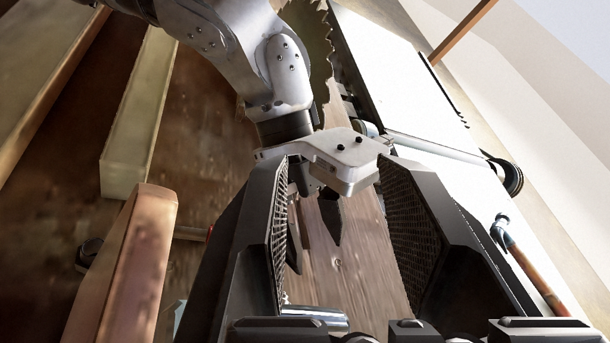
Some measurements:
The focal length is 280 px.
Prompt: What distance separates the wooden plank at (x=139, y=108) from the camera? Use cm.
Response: 24.9 cm

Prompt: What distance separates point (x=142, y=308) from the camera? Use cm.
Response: 8.5 cm

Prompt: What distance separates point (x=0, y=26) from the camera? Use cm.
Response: 25.7 cm

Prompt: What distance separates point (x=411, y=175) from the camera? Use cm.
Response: 7.2 cm

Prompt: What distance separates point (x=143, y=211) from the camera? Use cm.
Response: 10.0 cm

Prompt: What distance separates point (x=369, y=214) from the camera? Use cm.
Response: 40.8 cm

